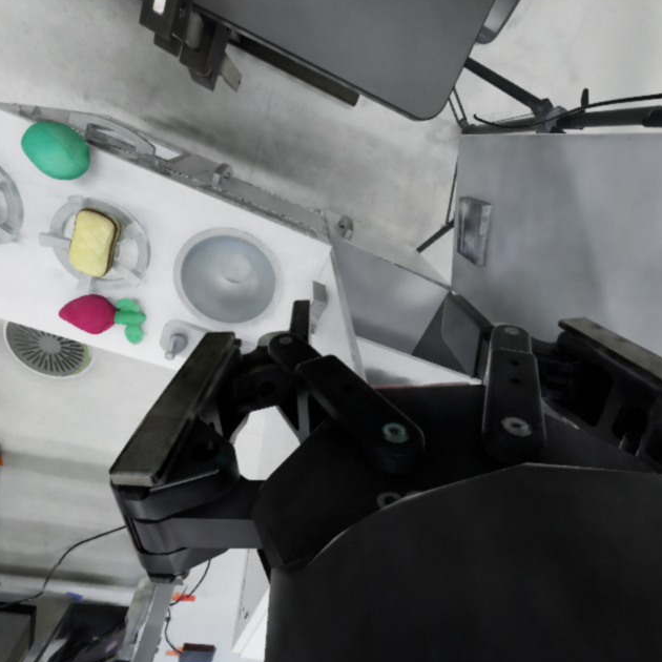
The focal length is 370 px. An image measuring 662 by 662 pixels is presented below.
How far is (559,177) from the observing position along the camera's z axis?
1.171 ft

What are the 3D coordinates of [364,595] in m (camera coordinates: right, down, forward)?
(0.003, 0.027, 0.039)

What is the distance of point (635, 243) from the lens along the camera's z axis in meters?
0.280

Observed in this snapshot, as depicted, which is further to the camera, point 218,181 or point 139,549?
point 218,181

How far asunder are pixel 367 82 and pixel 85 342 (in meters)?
0.585

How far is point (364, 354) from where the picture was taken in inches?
15.83

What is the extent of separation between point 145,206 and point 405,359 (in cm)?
41.4

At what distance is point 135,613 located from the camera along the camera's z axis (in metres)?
1.496

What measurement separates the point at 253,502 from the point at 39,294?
658 millimetres

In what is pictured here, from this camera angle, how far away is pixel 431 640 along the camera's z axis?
0.033 meters

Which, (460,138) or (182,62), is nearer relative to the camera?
(182,62)

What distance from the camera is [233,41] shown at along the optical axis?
0.770 metres

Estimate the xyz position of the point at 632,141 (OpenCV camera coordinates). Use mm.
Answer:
(221, -139, 273)

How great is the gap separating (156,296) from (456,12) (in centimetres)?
51.6

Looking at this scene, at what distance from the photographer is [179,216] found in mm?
530

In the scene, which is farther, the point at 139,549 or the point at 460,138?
the point at 460,138

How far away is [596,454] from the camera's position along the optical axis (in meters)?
0.079
